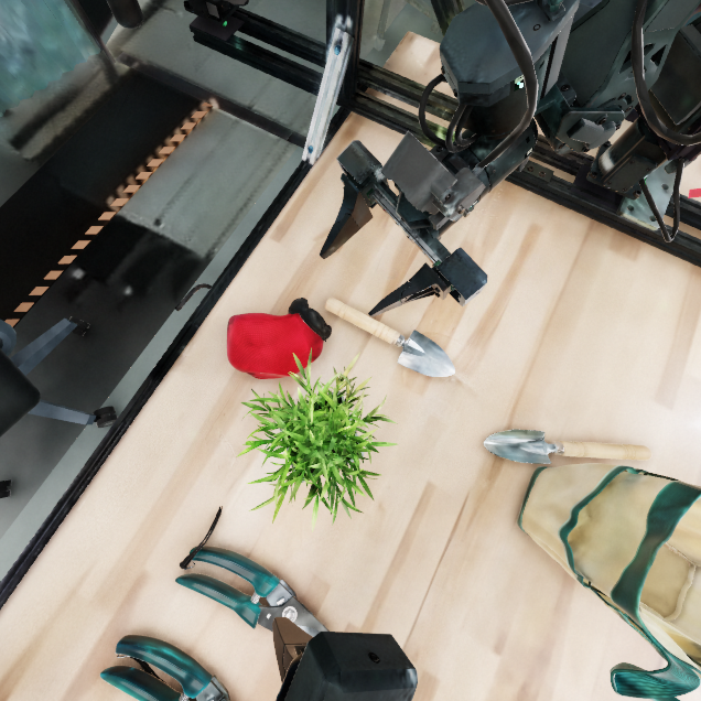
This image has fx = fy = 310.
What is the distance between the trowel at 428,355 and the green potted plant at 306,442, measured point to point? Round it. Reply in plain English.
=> My estimate is 8 inches.
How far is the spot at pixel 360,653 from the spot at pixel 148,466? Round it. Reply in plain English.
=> About 11 inches, straight-line.
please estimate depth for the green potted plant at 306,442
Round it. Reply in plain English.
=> That's 9 inches.
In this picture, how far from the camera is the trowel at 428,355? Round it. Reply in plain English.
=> Its depth is about 14 inches.
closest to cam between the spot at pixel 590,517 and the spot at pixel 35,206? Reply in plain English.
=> That would be the spot at pixel 590,517.
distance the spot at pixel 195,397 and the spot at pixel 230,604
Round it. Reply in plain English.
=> The distance is about 8 inches.
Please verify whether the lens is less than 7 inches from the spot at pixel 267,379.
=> no
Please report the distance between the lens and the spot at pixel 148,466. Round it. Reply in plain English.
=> Depth: 13 inches.
